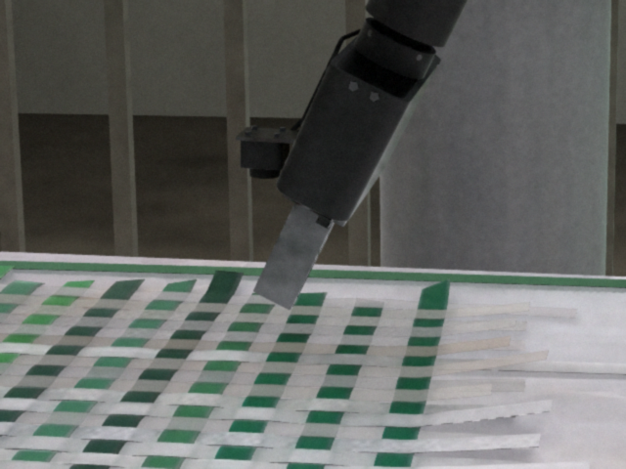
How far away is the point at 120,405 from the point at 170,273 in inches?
9.61

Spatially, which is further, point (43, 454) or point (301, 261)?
point (301, 261)

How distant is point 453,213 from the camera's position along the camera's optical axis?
4.834 ft

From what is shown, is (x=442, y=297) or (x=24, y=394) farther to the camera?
(x=442, y=297)

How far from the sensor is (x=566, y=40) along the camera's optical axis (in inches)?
56.89

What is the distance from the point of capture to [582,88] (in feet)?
4.805

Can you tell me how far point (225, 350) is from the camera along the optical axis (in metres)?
1.059

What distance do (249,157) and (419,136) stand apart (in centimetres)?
41.4

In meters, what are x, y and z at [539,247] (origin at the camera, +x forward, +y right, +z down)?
(1.476, 0.170, 0.010)

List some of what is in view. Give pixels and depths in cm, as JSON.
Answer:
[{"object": "green strip", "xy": [314, 273], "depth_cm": 120.7}]

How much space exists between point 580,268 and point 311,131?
1.778 ft

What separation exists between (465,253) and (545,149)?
99 millimetres

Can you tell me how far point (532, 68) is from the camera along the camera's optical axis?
4.723 ft

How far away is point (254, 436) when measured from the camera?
3.055 feet

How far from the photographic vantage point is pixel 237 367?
3.379 feet

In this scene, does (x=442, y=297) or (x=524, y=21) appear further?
(x=524, y=21)

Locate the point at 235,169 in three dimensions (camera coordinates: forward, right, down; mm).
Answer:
(1947, -77, -64)

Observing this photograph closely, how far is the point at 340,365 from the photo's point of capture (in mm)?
1030
